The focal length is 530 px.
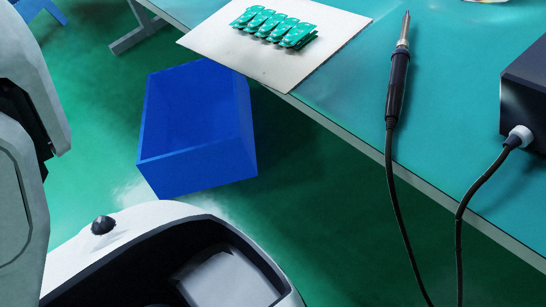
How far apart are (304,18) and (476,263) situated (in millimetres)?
788

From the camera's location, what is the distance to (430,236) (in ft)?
4.09

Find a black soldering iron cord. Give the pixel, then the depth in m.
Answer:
(458, 234), 0.404 m

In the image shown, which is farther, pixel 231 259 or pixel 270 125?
pixel 270 125

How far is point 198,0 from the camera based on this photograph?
73.6cm

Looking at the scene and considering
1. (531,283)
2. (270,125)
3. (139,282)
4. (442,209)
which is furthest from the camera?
(270,125)

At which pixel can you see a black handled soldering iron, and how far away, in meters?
(402, 53), 0.511 meters

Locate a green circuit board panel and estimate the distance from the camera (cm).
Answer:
(302, 27), 59.1 cm

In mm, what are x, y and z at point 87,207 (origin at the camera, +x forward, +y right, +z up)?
(1638, -570, -164)

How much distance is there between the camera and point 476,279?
1.15 metres

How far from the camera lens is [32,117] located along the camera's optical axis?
57.7 cm

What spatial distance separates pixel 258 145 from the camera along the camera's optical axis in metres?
1.62

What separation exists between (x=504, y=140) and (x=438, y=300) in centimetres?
79.5

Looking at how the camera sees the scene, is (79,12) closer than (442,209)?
No

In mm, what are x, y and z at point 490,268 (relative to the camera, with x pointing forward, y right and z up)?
(1154, 470, -248)

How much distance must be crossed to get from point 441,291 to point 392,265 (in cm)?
12.3

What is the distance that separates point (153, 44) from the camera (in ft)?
7.24

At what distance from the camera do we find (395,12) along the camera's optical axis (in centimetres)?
59.0

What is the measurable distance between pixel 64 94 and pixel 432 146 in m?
1.95

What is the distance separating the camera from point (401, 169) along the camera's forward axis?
1.492ft
